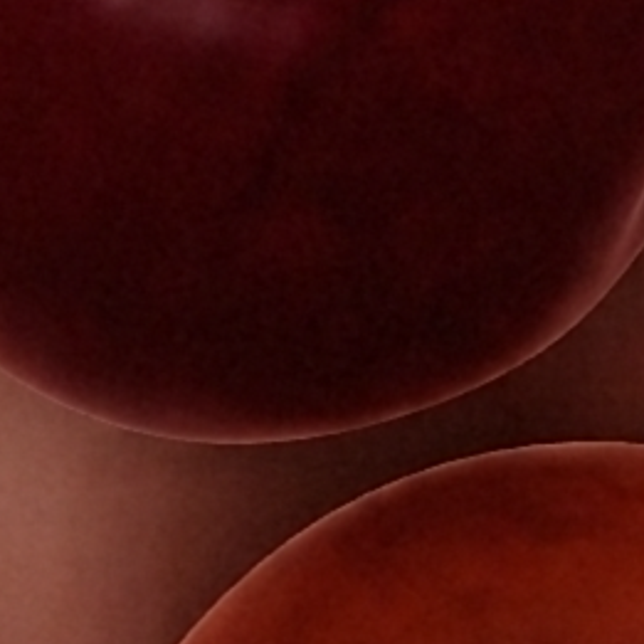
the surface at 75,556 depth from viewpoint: 12.5cm
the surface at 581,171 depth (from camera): 7.0cm
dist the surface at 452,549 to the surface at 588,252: 1.8cm
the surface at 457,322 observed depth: 7.6cm
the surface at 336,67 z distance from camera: 6.3cm
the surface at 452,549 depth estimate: 8.0cm
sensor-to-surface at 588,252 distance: 7.7cm
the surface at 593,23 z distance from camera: 6.5cm
